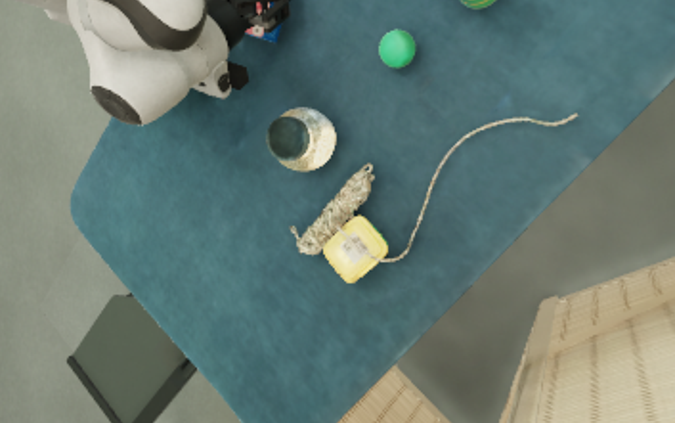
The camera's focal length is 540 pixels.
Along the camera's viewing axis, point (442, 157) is 79.0 cm out.
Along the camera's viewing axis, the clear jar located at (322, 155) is 82.3 cm out.
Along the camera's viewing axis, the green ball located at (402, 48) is 75.3 cm out.
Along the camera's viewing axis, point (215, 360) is 100.4 cm out.
